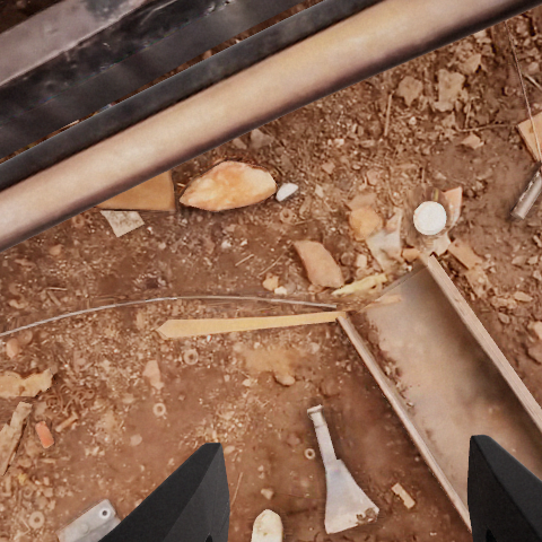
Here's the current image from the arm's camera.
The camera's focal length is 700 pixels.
[request] What distance separates the orange pointed stone at <246, 182> from the camera? Measure in metres. Roughly is fine. Digits only.
[reply] 0.78
[request] Which is greater in size, the orange pointed stone at <246, 182> or the flat reddish-brown fragment at <314, 263>?
[reply] orange pointed stone
[request] Is the flat reddish-brown fragment at <314, 263> small enough across to fit a 0.075 m opening? Yes or no?
[reply] yes
[request] What gripper opening do I need for the white bottle cap at <430, 217>? Measure in metres. Roughly is fine. Digits only.
[reply] 0.03
